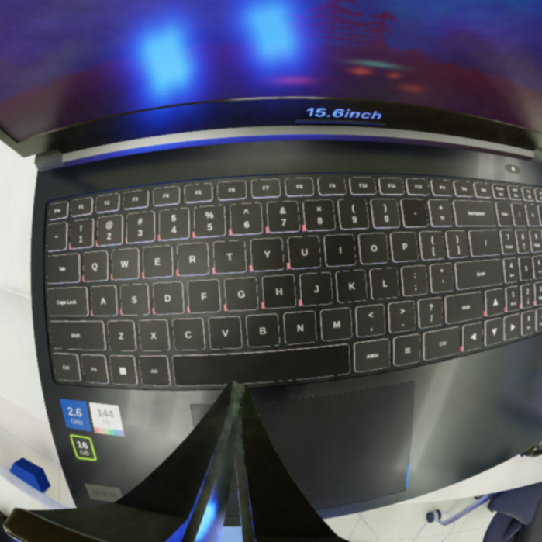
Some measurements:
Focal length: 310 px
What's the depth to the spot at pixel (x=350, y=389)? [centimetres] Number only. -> 14.6
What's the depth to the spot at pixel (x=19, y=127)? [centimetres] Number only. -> 10.6
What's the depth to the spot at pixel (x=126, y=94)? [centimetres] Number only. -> 10.6
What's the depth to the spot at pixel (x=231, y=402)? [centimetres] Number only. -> 8.8
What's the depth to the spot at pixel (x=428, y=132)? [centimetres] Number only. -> 14.8
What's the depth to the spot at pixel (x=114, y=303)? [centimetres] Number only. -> 14.2
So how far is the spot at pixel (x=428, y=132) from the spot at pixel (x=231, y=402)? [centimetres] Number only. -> 16.7
